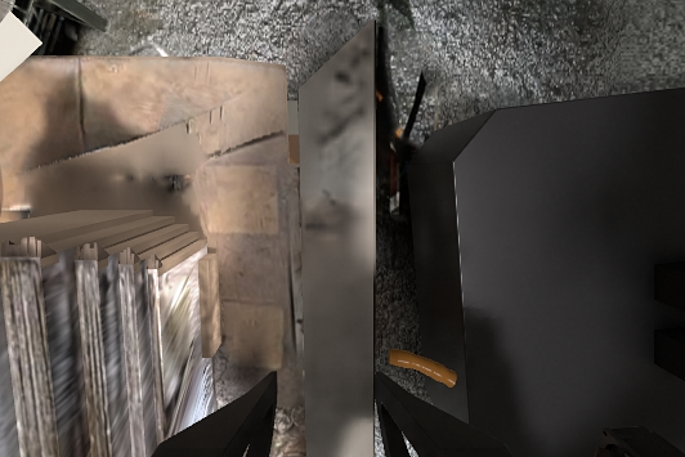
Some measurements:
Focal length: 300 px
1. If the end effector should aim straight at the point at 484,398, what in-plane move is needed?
right: 0.233m and down: 0.217m
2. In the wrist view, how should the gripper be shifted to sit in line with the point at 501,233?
right: 0.242m and up: 0.022m
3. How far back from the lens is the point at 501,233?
0.405m
